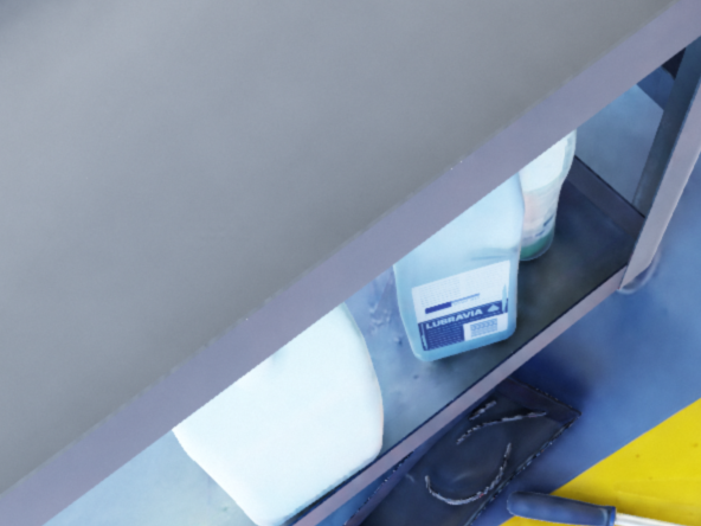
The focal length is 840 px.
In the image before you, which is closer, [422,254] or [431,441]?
[422,254]

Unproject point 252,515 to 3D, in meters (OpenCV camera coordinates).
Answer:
(-0.087, 0.226, 0.732)

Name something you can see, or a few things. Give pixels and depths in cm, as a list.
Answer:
- black tray (433, 517): 83.7 cm

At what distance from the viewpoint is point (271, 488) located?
2.227ft

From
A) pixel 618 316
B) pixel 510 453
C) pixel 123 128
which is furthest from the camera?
pixel 618 316

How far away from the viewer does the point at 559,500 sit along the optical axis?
809 mm

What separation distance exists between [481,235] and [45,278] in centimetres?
33.2

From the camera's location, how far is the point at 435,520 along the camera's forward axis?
835 millimetres

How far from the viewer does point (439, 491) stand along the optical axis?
2.782 ft

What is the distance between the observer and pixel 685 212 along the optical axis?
96.1cm

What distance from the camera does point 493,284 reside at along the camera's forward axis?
747 millimetres

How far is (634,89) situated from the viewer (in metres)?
1.045

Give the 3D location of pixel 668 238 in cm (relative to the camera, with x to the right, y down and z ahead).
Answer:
(35.2, -2.6, 94.9)

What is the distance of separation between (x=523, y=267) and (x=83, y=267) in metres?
0.516

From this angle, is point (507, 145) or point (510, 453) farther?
point (510, 453)

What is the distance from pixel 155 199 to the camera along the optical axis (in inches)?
20.33

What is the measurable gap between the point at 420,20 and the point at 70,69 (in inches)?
9.35

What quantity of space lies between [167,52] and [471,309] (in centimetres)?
36.3
